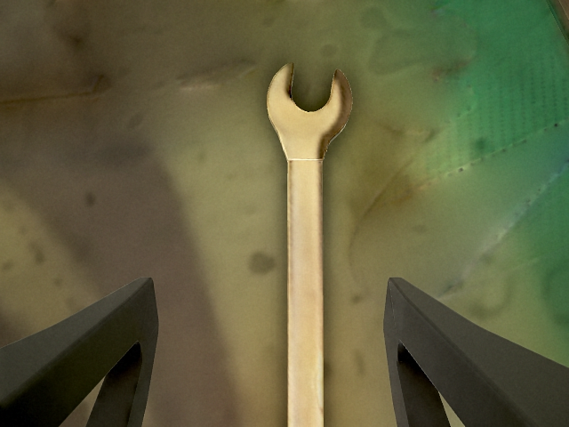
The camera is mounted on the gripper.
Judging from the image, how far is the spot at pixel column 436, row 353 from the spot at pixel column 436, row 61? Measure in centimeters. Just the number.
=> 15.9
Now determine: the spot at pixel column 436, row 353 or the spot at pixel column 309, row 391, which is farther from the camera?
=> spot at pixel column 309, row 391
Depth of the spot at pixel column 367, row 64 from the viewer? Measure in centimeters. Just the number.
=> 21.6
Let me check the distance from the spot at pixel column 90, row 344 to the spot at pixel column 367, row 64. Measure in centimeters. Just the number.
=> 16.7
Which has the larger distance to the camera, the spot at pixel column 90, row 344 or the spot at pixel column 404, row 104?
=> spot at pixel column 404, row 104
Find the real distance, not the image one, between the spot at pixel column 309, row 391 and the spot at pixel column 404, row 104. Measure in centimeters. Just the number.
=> 11.5
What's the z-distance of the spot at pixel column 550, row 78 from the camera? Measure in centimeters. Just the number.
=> 21.4
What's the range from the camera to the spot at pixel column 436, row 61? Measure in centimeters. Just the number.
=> 21.6
